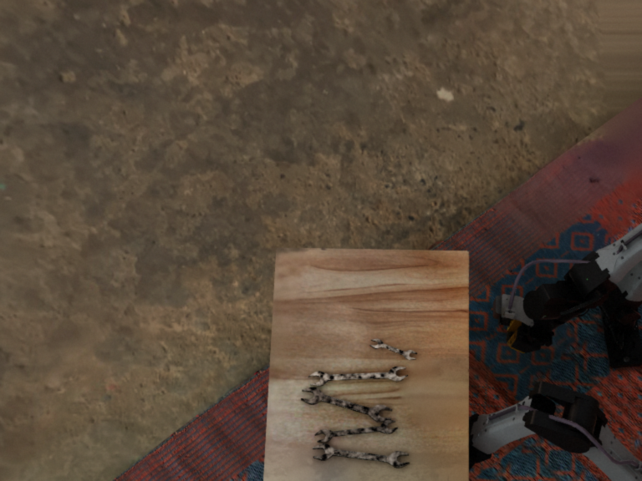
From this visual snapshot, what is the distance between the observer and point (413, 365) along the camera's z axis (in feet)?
13.691

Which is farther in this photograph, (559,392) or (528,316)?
(528,316)

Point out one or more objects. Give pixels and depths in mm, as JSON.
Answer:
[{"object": "long silver wrench", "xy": [374, 413], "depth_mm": 4114}, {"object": "light wooden table", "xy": [416, 301], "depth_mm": 4246}]

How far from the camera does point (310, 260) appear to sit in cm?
430.0

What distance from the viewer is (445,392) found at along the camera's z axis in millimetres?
4140

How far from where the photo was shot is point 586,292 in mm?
4282

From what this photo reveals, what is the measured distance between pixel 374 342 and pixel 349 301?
101 mm

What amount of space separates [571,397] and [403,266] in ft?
1.486

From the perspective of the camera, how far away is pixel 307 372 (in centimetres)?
417.1

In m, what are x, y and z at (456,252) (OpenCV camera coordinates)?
(0.263, 0.023, 4.301)

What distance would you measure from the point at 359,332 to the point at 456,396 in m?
0.226

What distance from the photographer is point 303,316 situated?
4.235 m

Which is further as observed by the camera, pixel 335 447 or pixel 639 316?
pixel 639 316

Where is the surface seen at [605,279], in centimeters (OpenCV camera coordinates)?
(54.6, 7.5, 426.5)

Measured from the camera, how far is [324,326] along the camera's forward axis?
422.2 centimetres

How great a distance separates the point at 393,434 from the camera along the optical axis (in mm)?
4097

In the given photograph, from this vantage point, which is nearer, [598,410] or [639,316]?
[598,410]

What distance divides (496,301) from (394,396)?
36.8cm
